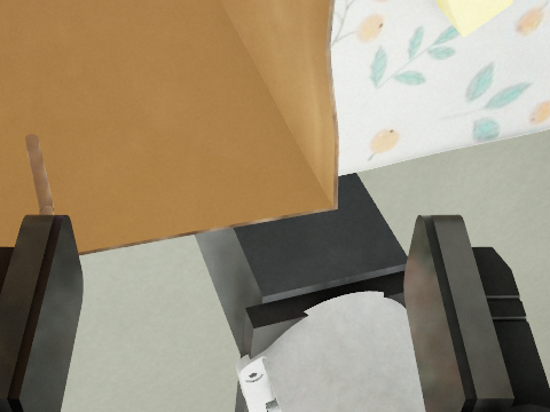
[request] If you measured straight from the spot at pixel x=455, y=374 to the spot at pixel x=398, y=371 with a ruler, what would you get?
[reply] 55.0 cm
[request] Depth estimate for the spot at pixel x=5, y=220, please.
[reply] 17.9 cm
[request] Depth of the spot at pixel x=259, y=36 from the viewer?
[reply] 20.4 cm
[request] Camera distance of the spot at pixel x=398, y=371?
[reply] 64.6 cm
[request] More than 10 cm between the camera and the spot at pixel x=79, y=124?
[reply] yes
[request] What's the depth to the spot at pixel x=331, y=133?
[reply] 17.2 cm
